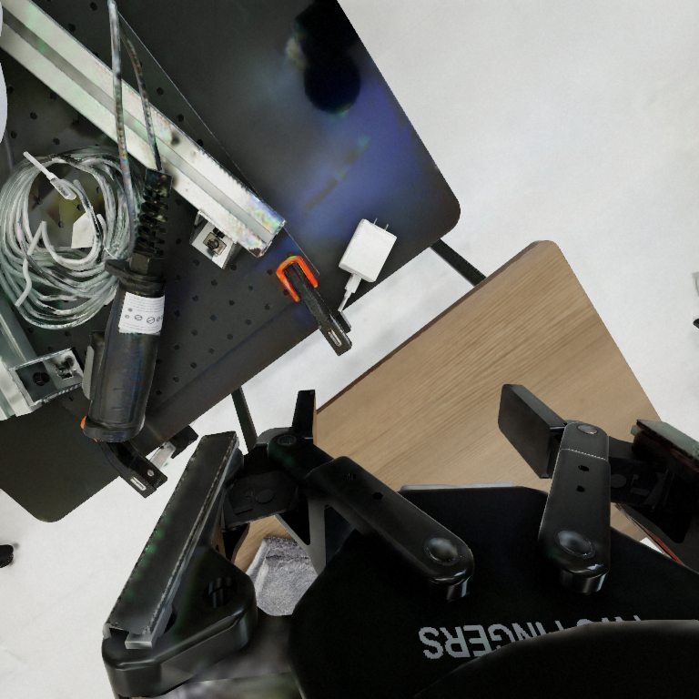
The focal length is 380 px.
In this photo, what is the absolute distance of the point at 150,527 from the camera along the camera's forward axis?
50.95 inches

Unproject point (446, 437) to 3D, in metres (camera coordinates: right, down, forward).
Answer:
(0.119, 0.108, 0.465)

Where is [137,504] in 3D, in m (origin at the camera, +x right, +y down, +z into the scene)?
(-0.707, 0.519, 1.266)

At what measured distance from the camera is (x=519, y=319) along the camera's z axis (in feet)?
1.41

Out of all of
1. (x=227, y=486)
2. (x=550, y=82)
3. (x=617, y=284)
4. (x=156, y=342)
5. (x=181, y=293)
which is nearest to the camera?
(x=227, y=486)

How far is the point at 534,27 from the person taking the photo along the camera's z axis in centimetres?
95.9

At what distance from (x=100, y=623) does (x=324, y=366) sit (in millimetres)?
1290

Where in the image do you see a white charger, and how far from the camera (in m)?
[358, 256], 0.361 m

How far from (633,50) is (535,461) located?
1363 mm

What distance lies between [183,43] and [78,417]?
379mm

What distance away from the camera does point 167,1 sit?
1.058 feet

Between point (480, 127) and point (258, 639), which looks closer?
point (258, 639)

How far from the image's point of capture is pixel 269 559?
0.46 m

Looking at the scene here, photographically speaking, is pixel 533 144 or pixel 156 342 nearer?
pixel 156 342

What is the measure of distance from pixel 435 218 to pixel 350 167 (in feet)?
0.32

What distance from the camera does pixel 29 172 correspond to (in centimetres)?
33.1

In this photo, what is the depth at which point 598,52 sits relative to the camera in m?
0.98

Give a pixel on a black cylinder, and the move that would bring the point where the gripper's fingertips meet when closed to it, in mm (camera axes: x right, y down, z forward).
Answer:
[126,365], offset (-225, -7, 168)

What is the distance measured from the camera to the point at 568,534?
7.3 centimetres
